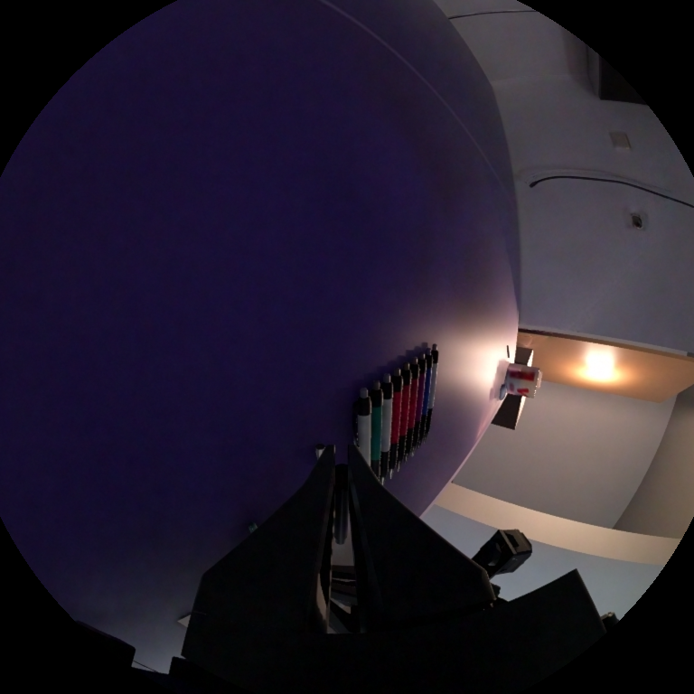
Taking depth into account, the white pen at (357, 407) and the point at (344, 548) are 7.5in apart.
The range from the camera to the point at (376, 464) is 9.8in.
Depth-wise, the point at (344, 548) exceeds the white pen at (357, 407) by 1.3in.
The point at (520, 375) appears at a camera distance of 32.9in.
